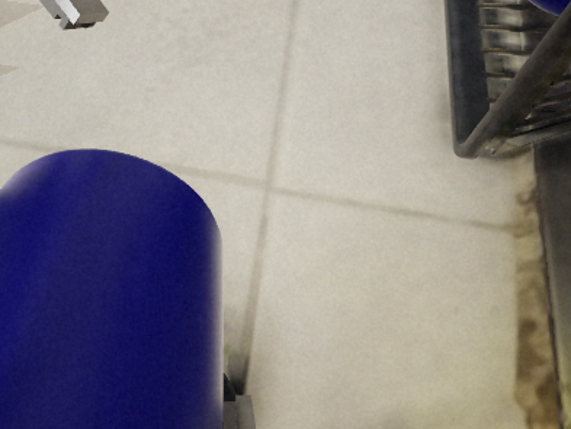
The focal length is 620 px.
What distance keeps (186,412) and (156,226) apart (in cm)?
4.3

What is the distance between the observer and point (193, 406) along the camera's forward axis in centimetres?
12.0

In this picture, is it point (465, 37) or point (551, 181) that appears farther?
point (465, 37)

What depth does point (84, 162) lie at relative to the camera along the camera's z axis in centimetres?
14.9

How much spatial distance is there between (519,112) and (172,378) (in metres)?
0.34

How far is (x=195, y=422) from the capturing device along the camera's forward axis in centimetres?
11.9

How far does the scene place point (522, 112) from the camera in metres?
0.40

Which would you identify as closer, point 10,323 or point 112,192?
point 10,323

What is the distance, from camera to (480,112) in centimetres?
46.1

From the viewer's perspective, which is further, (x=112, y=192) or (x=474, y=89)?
(x=474, y=89)

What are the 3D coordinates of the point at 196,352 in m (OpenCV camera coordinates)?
(-0.019, 0.028, 0.129)

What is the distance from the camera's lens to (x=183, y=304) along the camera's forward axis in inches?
5.23

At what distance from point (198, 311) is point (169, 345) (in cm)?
1.6

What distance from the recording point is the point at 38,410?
0.318 ft

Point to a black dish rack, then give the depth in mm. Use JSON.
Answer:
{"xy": [464, 38], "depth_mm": 494}

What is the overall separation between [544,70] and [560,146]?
13.8 centimetres

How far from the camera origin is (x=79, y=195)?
139mm

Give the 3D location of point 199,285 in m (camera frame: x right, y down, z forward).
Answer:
(-0.020, 0.016, 0.143)
